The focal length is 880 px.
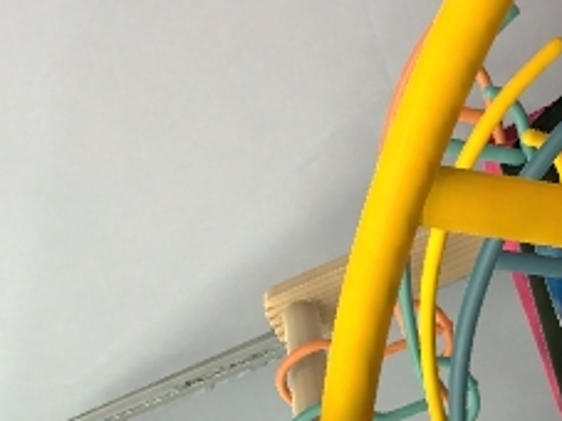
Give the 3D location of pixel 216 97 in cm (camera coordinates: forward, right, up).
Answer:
(60.4, -4.2, 7.6)

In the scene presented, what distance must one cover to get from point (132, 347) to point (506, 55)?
389mm

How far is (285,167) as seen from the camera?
0.658 meters

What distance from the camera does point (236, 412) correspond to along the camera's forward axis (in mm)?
795

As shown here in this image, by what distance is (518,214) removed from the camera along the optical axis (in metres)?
0.105

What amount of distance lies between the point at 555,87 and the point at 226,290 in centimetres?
31.0

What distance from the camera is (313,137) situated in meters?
0.644

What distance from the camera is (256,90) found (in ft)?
1.988

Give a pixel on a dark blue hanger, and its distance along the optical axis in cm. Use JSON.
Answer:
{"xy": [498, 258], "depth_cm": 30.8}

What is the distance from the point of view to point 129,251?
0.682 metres

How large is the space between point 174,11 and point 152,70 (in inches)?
1.76

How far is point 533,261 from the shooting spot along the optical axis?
1.014ft

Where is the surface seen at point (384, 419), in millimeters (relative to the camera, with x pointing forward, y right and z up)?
(490, 58, -118)

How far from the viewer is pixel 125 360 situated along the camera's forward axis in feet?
2.516
